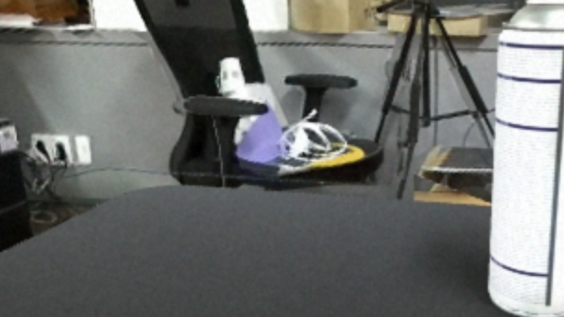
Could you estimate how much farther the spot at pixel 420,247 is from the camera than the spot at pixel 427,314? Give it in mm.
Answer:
100 millimetres
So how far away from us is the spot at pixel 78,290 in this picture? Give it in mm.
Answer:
456 millimetres
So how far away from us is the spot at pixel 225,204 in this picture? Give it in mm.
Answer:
610 millimetres
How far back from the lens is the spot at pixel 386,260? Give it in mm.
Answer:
465 millimetres
